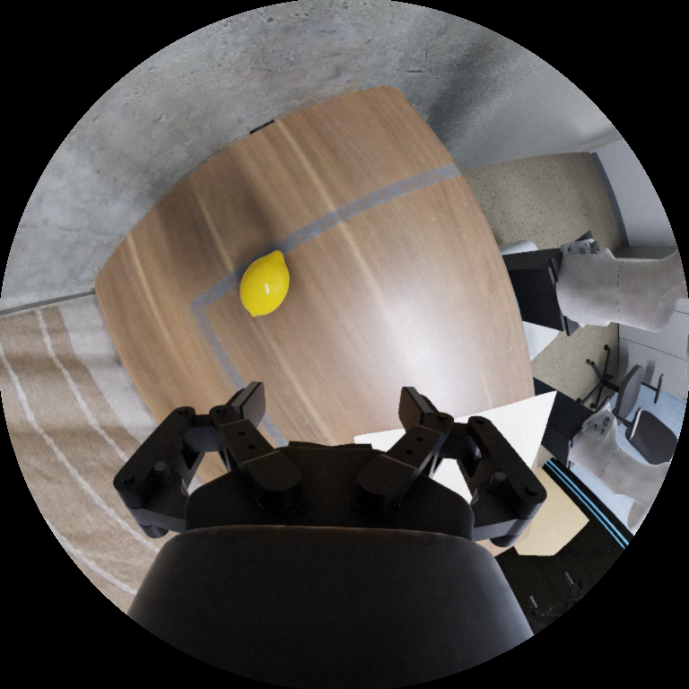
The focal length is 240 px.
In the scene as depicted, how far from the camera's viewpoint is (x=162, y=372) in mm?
353

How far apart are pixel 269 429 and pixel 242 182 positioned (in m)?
0.41

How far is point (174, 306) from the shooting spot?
0.33 metres

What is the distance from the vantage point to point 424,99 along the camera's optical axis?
31.5 centimetres

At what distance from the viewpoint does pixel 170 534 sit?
263 mm

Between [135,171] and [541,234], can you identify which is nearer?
[135,171]

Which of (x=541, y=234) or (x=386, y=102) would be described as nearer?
(x=386, y=102)

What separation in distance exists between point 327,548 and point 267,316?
340 millimetres

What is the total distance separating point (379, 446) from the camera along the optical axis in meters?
0.39

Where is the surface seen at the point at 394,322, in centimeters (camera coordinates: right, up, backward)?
(7.2, 3.2, -34.1)

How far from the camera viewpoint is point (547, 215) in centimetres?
104.4

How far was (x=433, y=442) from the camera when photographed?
7.3 centimetres

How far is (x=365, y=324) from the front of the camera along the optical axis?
340 mm

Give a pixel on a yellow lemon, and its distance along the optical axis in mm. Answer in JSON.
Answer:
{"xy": [261, 292], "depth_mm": 268}

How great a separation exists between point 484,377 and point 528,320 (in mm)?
258

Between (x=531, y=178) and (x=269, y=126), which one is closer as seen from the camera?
(x=269, y=126)

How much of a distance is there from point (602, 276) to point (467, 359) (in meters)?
0.30

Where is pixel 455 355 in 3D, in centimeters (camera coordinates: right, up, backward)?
(17.7, -1.8, -35.4)
